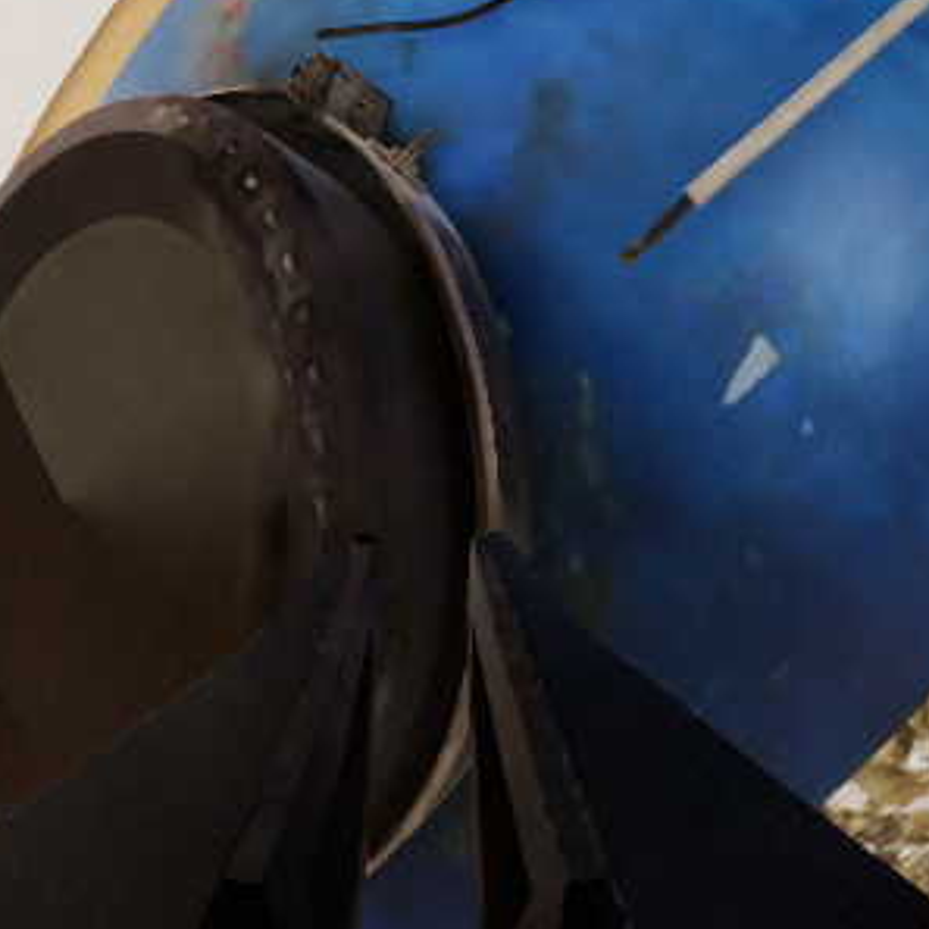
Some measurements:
Along the gripper's own axes, the loose black wire at 367,29 is offset from the fingertips by 19 millimeters left, 79 millimeters up and 156 millimeters forward.
Measured from the fingertips, the metal band at 492,417 is 57 millimeters away.
The side of the gripper that the white cable is on is the right.
To point straight at the white cable, the robot's hand shifts in its camera picture up.
The move that takes the tool tip to the point at 383,29, in its own frame, is 14 millimeters left, 79 millimeters up and 157 millimeters forward.
